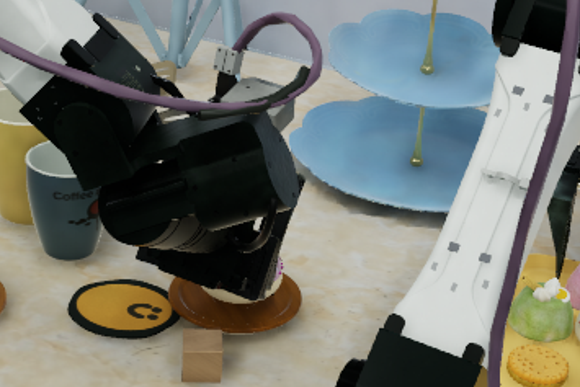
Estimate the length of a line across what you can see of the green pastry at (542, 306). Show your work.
Real size ≈ 5.0 cm
Edge pixels: (538, 341), (545, 282)
Apparent size = √((545 − 538)² + (341 − 282)²) = 59 px
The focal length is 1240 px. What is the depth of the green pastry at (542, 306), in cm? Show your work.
Depth = focal length × real size / apparent size = 1240 × 5.0 / 59 = 105.1 cm
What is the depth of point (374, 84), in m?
1.198
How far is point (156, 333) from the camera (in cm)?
98.0
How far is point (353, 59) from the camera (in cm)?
122.9
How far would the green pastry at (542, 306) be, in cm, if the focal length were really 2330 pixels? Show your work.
Depth = focal length × real size / apparent size = 2330 × 5.0 / 59 = 197.5 cm
